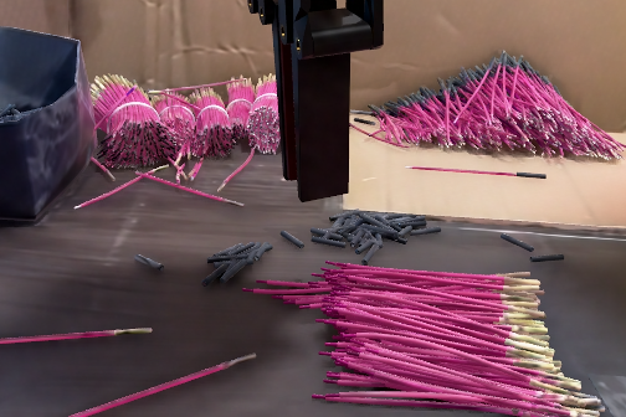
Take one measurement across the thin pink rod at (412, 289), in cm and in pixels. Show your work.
True size ≈ 9.1 cm
Opposite edges: (338, 275), (545, 315)
Size in pixels = sqrt((545 - 338)^2 + (315 - 275)^2) = 211 px
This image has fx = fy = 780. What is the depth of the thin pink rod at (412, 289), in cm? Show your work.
Distance from the camera = focal length * true size / size in pixels = 780 * 9.1 / 211 = 33.6 cm
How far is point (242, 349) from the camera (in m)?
0.334
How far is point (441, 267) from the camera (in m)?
0.416
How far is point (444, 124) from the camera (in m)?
0.606
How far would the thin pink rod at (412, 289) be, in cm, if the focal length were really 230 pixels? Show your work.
Distance from the camera = focal length * true size / size in pixels = 230 * 9.1 / 211 = 9.9 cm
